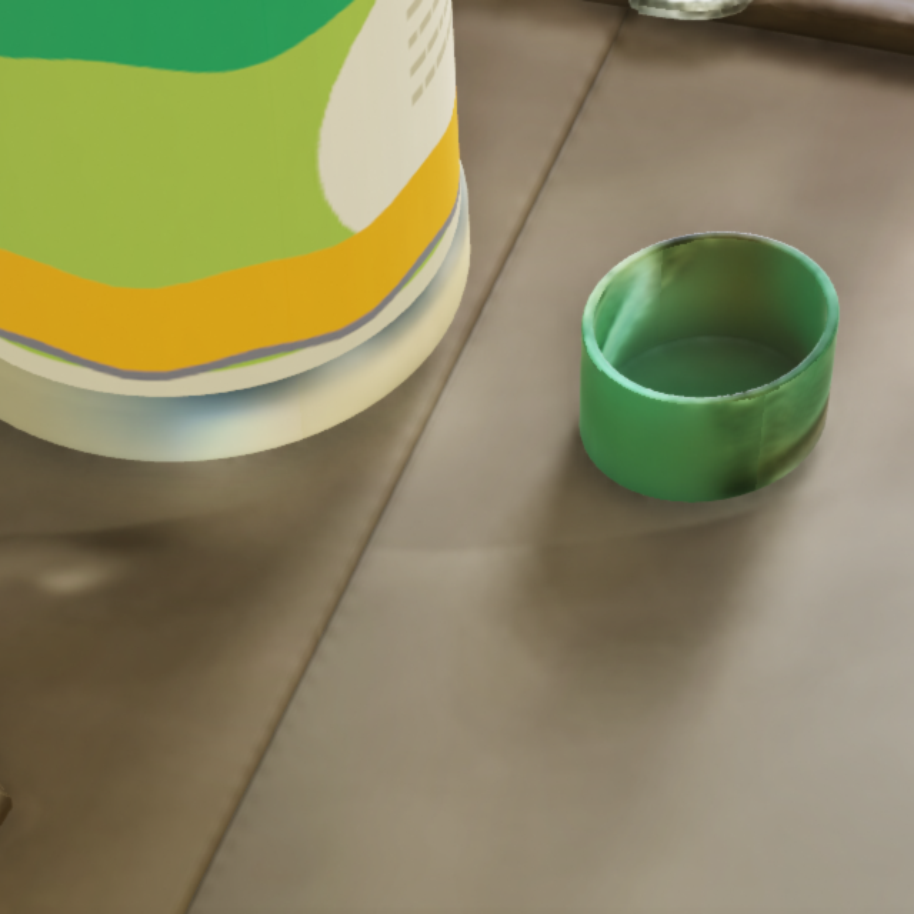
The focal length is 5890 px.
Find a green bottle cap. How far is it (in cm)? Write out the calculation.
Pixel: (671, 399)
Endpoints: (704, 501), (713, 231)
Apparent size = √((713 - 704)² + (501 - 231)²) = 270 px
Real size ≈ 4.7 cm
Distance = focal length · real size / apparent size = 5890 · 4.7 / 270 = 102.5 cm
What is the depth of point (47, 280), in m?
0.966
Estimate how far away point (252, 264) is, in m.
0.961
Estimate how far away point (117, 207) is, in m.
0.949
